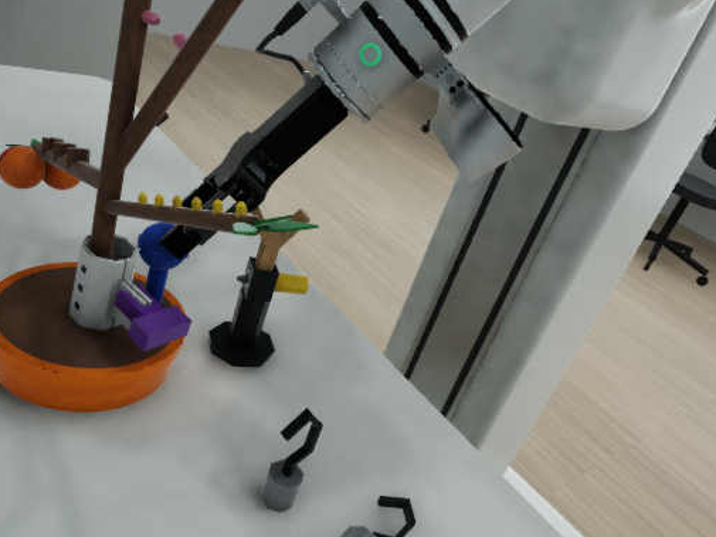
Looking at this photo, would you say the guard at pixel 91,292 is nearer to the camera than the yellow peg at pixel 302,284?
Yes.

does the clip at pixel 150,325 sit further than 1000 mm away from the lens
No.

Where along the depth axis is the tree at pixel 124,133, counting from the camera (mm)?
About 372 mm.

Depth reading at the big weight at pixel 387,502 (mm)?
About 401 mm.

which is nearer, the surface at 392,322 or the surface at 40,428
The surface at 40,428.

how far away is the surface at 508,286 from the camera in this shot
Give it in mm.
About 749 mm.

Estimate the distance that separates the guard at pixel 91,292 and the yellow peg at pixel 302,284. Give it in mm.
About 156 mm.

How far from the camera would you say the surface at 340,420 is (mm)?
About 478 mm.

